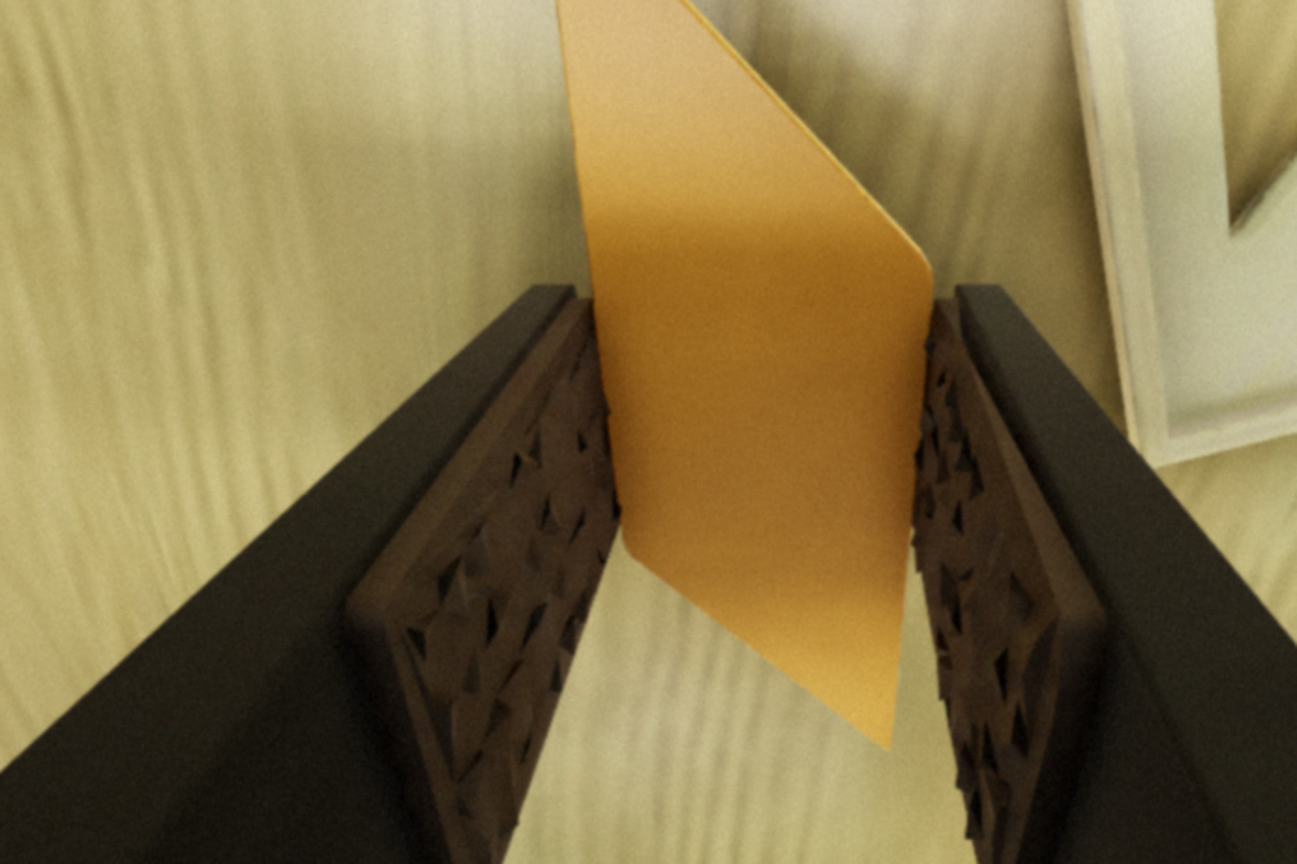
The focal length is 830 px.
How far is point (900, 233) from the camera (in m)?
0.069
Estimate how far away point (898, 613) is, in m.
0.090
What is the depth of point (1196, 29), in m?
0.091
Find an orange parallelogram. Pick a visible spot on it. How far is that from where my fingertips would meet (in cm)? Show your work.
Where the fingertips would meet: at (764, 415), depth ≈ 8.2 cm
Orange parallelogram: at (829, 323), depth ≈ 7.3 cm
Ahead = object depth − fingertip depth = 7.3 − 8.2 = -0.9 cm
Right of the fingertips ≈ 0.6 cm
Down from the fingertips ≈ -0.7 cm
Straight-line distance = √(ahead² + right² + down²) = √((-0.9)² + 0.6² + (-0.7)²) = 1.3 cm
